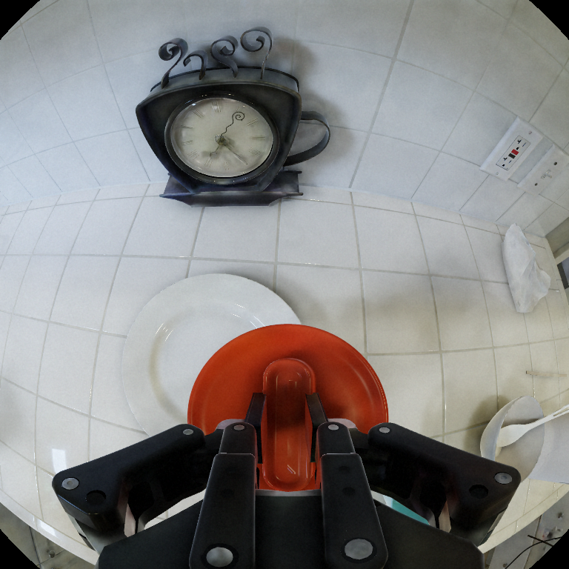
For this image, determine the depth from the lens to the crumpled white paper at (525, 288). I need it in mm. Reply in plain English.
That's 308 millimetres.
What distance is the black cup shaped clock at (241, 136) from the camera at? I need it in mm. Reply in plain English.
252 millimetres, roughly.
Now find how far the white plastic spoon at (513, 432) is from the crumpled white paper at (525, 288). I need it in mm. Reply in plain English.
Looks like 239 millimetres.
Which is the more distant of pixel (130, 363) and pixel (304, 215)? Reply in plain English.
pixel (304, 215)
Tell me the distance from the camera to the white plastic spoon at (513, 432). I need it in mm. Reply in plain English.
222 millimetres or so.
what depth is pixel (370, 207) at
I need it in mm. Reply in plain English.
I'd say 378 millimetres.
